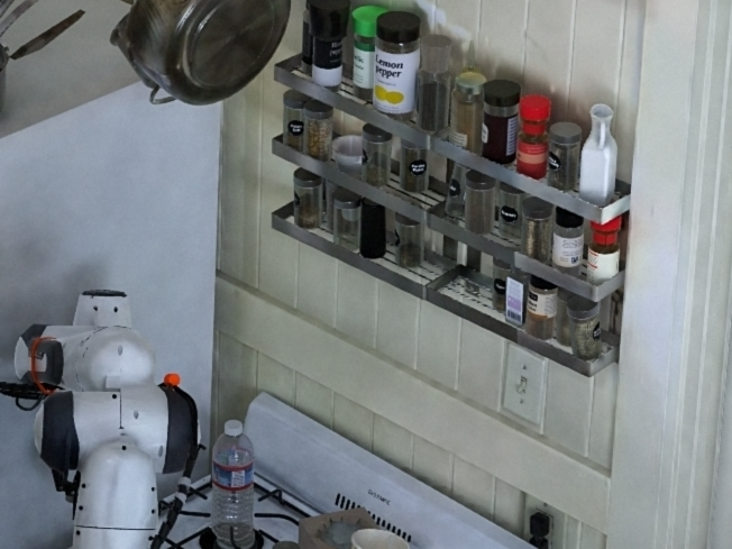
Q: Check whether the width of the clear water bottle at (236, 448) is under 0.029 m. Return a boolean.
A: False
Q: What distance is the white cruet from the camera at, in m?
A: 4.27 m.
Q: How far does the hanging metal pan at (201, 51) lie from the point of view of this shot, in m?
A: 4.32 m.
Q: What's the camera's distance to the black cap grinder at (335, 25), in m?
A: 4.48 m.
